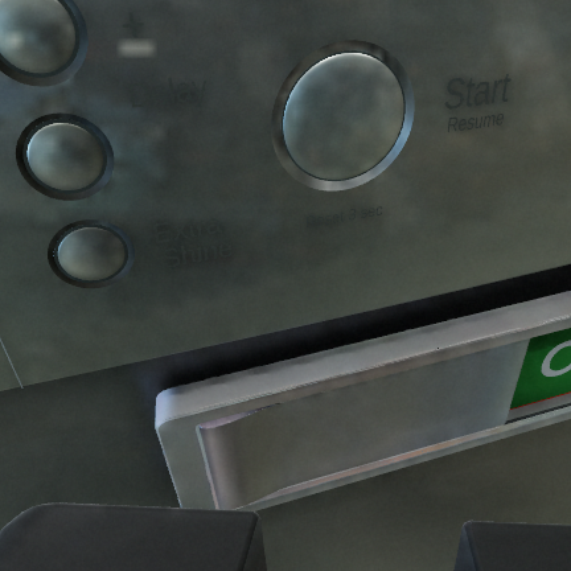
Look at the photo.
depth of the dirty clean sign magnet seen at (545,344): 172 millimetres
est. distance the dirty clean sign magnet seen at (545,344) to the spot at (221,442): 87 millimetres
camera range to the spot at (349,332): 159 millimetres
farther-by the spot at (179,390) vs the spot at (303,134): 44 millimetres
